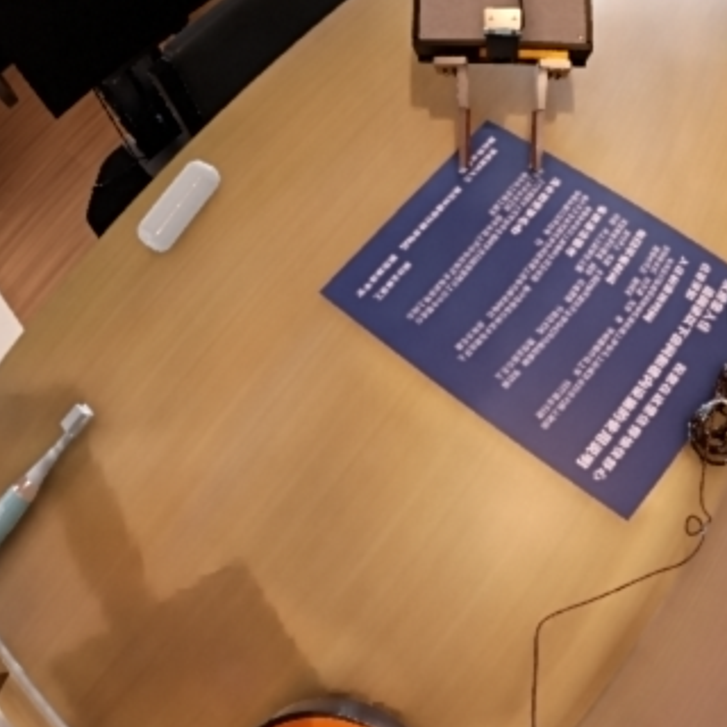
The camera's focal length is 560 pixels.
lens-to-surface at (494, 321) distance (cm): 37.9
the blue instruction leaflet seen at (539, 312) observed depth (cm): 37.4
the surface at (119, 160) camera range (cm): 114.9
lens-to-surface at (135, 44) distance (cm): 63.1
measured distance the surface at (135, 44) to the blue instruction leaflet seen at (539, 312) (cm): 64.4
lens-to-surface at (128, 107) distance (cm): 97.9
